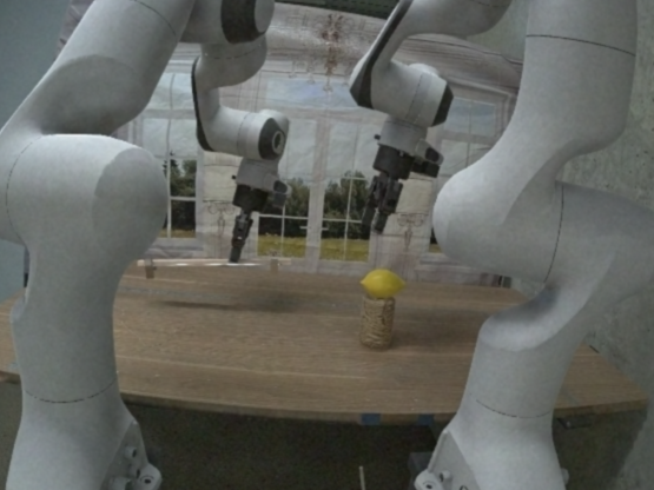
Is pixel (251, 50) in front of the yellow lemon seen at (390, 282), as seen from the camera? Yes or no? -> yes
Is the wooden hanger seen at (151, 264) in front of pixel (464, 59), as seen from the camera? Yes or no? -> yes
Is pixel (318, 458) in front of pixel (476, 15), as seen from the camera? Yes or no? -> no
Is pixel (81, 15) in front of pixel (416, 169), as seen from the camera? Yes or no? -> no
How much distance separates the camera from pixel (118, 20)? In mm, please. Digits only. -> 359
What's the distance between the yellow lemon seen at (390, 282) and the wooden hanger seen at (151, 264)? In mm, please. Digits only. -> 505
